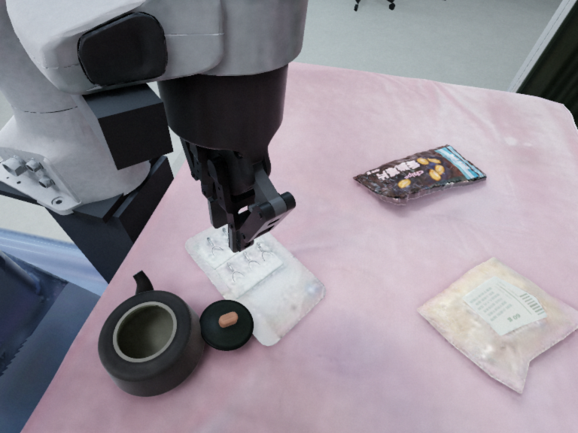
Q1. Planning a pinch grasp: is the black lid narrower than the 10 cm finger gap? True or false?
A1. true

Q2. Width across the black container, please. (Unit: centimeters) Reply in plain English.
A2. Probably around 10.0 cm.

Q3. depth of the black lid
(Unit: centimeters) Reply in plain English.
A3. The black lid sits about 34.1 cm away.

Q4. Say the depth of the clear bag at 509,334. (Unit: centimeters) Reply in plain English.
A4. The clear bag at 509,334 sits about 36.4 cm away.

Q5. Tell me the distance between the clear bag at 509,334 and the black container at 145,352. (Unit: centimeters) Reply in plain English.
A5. Close to 40.4 cm.

